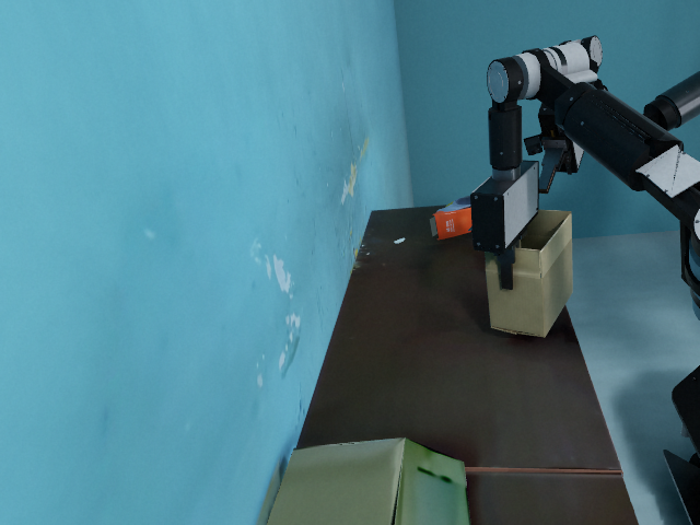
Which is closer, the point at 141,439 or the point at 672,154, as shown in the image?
the point at 141,439

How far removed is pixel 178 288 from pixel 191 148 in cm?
13.5

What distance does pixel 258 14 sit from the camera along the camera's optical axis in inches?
27.81

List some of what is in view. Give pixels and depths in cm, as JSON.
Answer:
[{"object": "brown cardboard box", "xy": [532, 312], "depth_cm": 82.2}]

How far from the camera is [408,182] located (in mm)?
2564

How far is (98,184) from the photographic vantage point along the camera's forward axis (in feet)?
1.239

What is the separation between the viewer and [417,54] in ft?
7.984

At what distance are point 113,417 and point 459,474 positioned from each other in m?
0.425

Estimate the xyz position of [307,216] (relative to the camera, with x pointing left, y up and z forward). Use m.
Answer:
(0.068, 0.075, 0.880)

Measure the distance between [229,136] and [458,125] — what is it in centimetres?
213.1

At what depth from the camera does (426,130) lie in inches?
102.00

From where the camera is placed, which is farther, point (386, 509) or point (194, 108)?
point (386, 509)

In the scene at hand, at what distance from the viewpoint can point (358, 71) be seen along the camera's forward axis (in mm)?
1403

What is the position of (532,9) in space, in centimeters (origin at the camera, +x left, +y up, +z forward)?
(-77.2, 107.3, 229.7)

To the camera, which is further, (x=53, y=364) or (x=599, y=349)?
(x=599, y=349)

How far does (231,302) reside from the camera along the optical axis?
1.897 ft

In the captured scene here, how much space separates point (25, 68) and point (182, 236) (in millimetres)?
194

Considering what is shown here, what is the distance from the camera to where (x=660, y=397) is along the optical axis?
1742 mm
